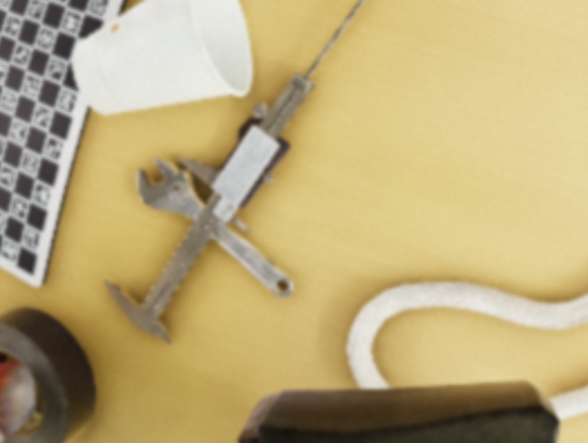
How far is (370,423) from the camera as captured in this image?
5.96 inches

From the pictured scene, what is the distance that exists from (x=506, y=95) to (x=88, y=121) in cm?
32.1

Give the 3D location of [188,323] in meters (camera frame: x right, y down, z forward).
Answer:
(-0.083, 0.079, 0.509)

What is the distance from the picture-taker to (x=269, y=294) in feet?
1.600

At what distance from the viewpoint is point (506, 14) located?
1.359ft

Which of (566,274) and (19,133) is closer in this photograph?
(566,274)

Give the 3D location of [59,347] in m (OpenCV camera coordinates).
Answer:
(-0.196, 0.104, 0.516)

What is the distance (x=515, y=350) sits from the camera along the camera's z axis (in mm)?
446

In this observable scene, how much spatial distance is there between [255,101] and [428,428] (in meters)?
0.356

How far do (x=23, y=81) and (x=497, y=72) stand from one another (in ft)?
1.236

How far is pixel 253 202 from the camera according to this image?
0.480 meters

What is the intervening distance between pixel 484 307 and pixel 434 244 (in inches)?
2.20

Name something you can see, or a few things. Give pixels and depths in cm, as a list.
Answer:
- cup (200, 61): 40.0 cm

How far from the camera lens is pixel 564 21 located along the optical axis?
1.327 feet

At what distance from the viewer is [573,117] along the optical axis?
0.413 metres

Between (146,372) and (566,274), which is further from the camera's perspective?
(146,372)

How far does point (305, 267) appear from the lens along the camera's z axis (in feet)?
1.566
